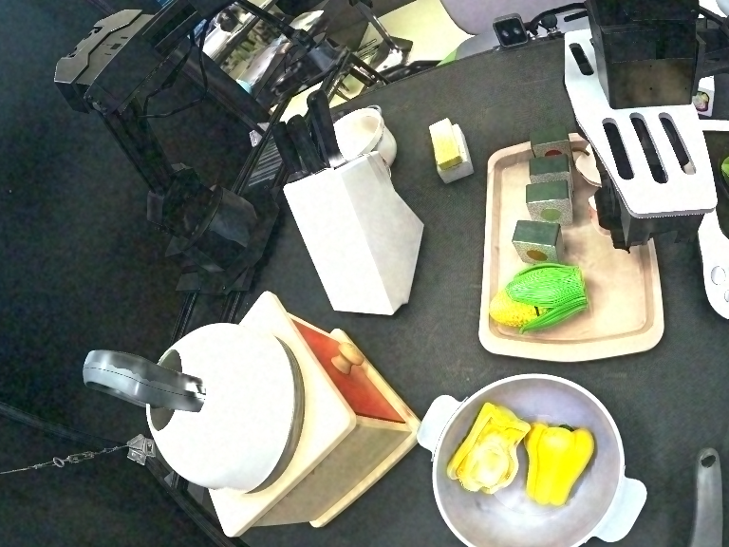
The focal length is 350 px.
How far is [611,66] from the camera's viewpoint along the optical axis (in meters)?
0.103

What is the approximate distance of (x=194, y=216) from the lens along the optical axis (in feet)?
1.595

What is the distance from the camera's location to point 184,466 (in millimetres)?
167

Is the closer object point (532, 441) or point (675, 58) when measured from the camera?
point (675, 58)

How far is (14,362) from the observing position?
1.108 feet

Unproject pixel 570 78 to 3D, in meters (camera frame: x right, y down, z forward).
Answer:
(0.112, -0.106, 0.143)

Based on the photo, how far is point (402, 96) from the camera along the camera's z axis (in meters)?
0.514

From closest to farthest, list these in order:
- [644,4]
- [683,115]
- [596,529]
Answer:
1. [644,4]
2. [683,115]
3. [596,529]

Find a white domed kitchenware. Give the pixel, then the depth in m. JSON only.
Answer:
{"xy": [254, 414], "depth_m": 0.177}

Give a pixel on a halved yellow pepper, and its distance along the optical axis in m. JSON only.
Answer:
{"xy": [488, 439], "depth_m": 0.196}

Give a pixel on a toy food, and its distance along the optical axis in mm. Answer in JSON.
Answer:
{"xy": [559, 313], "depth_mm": 215}

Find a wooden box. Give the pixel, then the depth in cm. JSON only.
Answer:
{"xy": [356, 406], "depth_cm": 22.3}

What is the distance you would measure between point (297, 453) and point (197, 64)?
93.9 centimetres

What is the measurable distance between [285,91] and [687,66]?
2.966ft

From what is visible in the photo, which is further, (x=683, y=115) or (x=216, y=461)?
(x=216, y=461)

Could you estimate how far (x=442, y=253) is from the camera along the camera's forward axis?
0.336 meters

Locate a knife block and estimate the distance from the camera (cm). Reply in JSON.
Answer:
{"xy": [370, 271], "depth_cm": 29.3}

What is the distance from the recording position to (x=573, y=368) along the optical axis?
21.7 centimetres

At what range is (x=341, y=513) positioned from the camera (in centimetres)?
26.7

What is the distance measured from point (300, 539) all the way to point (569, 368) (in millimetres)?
300

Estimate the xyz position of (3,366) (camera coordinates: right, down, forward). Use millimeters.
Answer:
(-580, 149, 320)

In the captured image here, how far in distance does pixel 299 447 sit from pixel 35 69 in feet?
2.490
